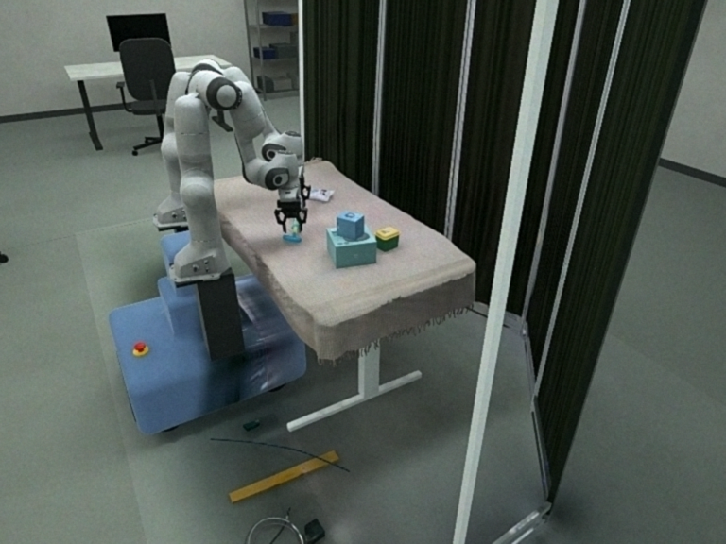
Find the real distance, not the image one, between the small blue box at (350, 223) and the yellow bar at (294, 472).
Best guess: 1.00 m.
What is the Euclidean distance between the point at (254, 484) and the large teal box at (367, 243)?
Around 1.02 m, point to point.
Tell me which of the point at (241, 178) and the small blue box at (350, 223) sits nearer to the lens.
It's the small blue box at (350, 223).
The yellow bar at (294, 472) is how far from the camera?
I'd say 2.06 m.
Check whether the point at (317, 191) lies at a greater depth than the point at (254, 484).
yes
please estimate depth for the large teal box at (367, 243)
It's about 1.99 m away.
